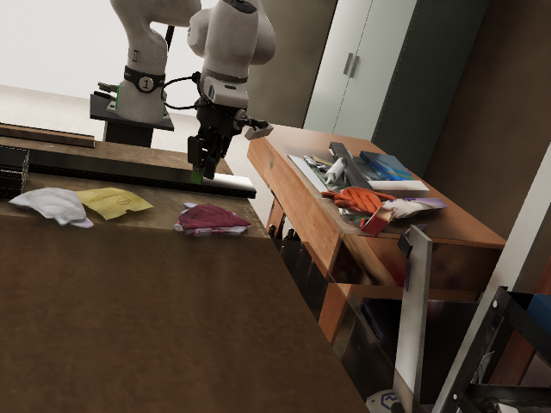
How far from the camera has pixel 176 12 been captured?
1.478m

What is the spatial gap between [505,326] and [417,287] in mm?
571

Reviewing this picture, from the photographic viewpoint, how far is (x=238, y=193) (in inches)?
49.57

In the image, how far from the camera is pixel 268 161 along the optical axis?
2.228 m

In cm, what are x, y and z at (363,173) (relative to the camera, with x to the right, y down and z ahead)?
(34.5, -13.0, 207.9)

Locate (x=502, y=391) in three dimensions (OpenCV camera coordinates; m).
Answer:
(0.640, 0.521, 1.501)

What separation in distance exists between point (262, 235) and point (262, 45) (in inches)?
15.20

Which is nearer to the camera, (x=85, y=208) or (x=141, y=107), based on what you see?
(x=85, y=208)

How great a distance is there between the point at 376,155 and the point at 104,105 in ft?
3.834

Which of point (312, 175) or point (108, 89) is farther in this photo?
point (312, 175)

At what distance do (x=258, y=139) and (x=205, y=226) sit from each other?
1.389 m

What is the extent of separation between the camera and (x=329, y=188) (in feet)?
5.937

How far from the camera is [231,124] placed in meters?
1.010

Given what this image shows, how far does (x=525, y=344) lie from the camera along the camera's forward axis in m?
1.527

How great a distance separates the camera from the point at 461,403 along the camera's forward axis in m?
1.431

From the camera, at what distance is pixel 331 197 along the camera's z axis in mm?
1713

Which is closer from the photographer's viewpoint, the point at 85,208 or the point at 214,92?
the point at 214,92
